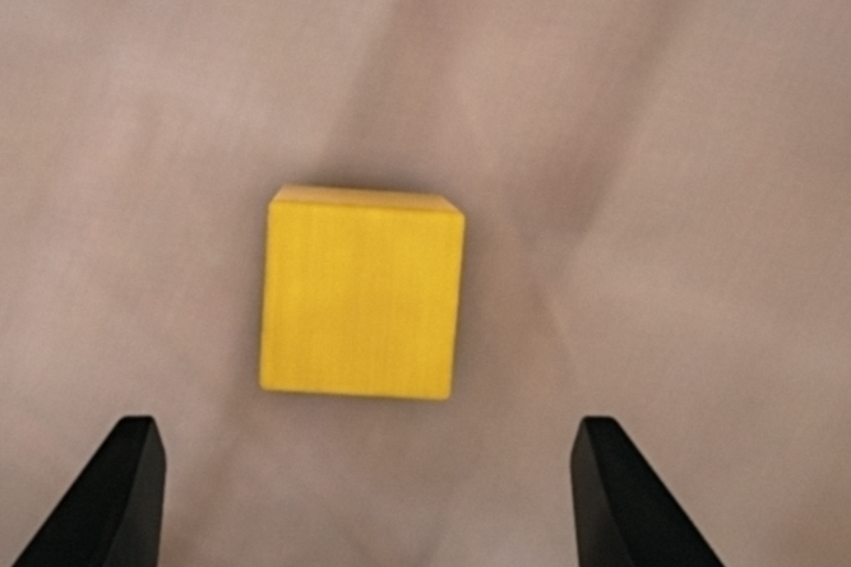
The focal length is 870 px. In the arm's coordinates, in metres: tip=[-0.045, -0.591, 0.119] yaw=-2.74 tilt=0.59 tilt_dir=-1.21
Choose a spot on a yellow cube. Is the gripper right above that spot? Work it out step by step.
Yellow cube: at (328, 273)
Where the gripper would land: (361, 390)
Error right in the image ≈ -0.005 m
Error up in the image ≈ 0.018 m
Image right, in the arm's axes = (cos(yaw), sin(yaw)) = (cos(-2.74), sin(-2.74)) = (-0.920, -0.391)
Image up, in the arm's axes = (-sin(yaw), cos(yaw)) = (0.391, -0.920)
Move = error right · image right + error up · image up = -0.005 · (-0.920, -0.391) + 0.018 · (0.391, -0.920) = (0.012, -0.015) m
Target = tip + move = (-0.045, -0.591) + (0.012, -0.015) = (-0.033, -0.606) m
Length of the move = √(0.012² + (-0.015)²) = 0.019 m
Lined up (within 0.02 m)? 0.019 < 0.02, so yes
